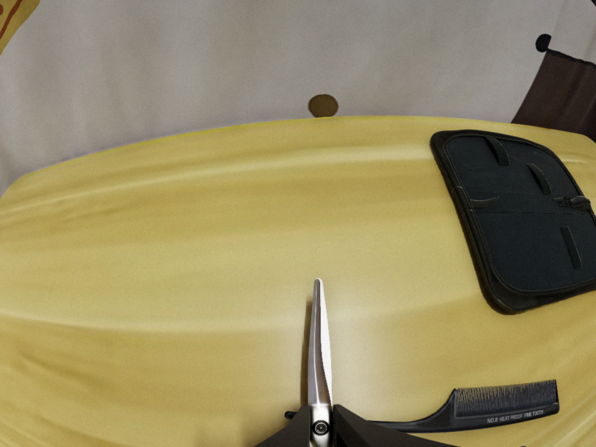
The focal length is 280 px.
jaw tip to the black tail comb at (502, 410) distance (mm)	125
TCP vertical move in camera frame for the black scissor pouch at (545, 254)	up
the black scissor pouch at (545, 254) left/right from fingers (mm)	right 200
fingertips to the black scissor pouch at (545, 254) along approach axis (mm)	61
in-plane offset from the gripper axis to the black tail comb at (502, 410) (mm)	right 120 / down 31
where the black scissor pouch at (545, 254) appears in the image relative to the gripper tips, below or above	above
